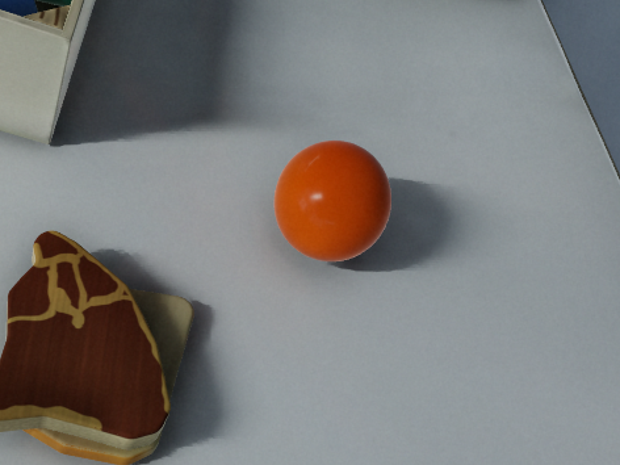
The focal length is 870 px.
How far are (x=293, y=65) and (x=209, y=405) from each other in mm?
204

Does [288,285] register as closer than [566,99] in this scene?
Yes

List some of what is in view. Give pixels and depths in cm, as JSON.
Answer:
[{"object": "toy steak", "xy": [116, 398], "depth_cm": 29.9}, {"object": "orange sphere", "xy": [325, 223], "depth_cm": 35.5}]

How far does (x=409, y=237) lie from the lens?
1.360 ft

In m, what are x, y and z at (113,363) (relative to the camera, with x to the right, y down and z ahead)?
(-0.069, 0.046, 0.306)

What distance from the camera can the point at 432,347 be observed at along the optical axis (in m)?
0.380

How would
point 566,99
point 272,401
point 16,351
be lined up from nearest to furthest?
point 16,351 → point 272,401 → point 566,99

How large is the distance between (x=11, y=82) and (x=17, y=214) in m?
0.054

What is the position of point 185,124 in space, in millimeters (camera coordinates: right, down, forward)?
(-59, -51, 413)

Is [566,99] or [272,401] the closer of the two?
[272,401]

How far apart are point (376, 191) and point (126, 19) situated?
0.564 ft

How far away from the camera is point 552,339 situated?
1.327 ft

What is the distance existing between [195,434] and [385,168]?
0.577 feet

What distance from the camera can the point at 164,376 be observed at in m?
0.323

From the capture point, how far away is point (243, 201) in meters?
0.396

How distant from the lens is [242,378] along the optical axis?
1.123 ft

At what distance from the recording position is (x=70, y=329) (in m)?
0.309

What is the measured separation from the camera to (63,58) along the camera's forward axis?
1.116ft
